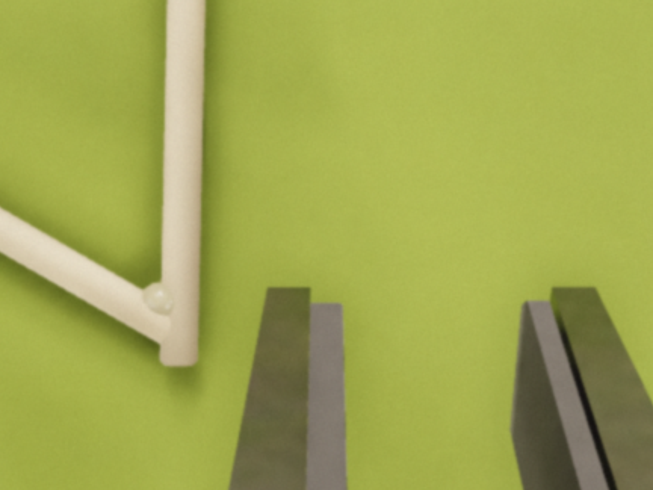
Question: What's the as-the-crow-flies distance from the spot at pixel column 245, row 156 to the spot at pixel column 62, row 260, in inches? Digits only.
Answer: 1.1

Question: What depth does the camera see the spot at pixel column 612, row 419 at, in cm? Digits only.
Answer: 7.9

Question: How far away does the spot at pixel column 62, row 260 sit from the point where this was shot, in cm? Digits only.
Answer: 12.4

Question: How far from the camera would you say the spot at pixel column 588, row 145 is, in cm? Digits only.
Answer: 13.2

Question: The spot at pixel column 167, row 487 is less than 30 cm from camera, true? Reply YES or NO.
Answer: YES.

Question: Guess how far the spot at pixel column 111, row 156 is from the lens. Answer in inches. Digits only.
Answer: 5.1

